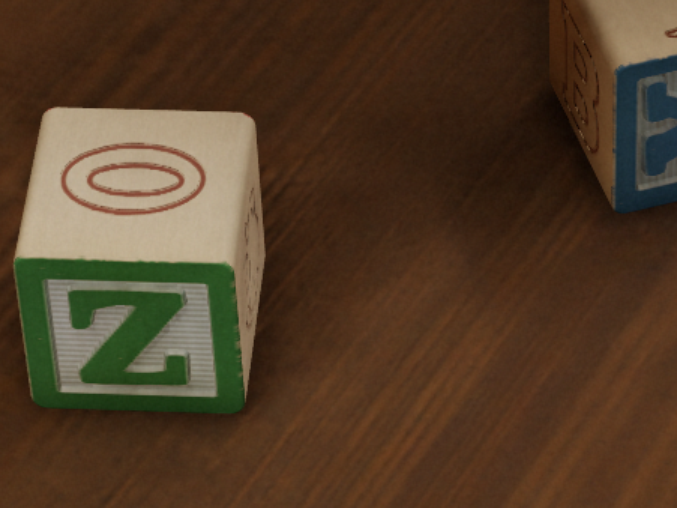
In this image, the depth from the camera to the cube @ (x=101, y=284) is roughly 21.2 inches.
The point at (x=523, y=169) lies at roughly 23.1 inches from the camera.
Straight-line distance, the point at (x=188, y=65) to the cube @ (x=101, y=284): 3.0 inches.
